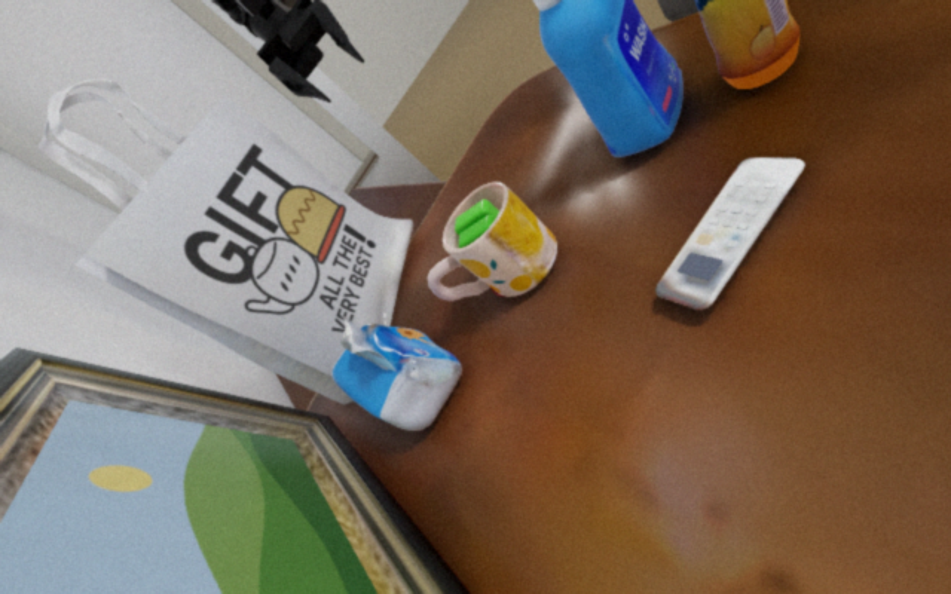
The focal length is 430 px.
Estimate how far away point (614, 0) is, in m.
0.393
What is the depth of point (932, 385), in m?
0.233
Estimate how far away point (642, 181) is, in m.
0.464
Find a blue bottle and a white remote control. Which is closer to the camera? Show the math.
Blue bottle: at (623, 112), depth ≈ 43.8 cm
White remote control: at (751, 187), depth ≈ 35.0 cm
Compare the depths: 35.0 < 43.8
Closer: white remote control
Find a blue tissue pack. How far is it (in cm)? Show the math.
Position in the image: (416, 377)
Endpoints: (343, 346), (447, 398)
Apparent size = sqrt((447 - 343)^2 + (398 - 346)^2) = 116 px
Real size ≈ 12.8 cm
Depth = focal length * real size / apparent size = 430 * 12.8 / 116 = 47.4 cm
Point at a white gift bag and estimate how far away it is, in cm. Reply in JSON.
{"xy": [242, 205], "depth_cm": 57.5}
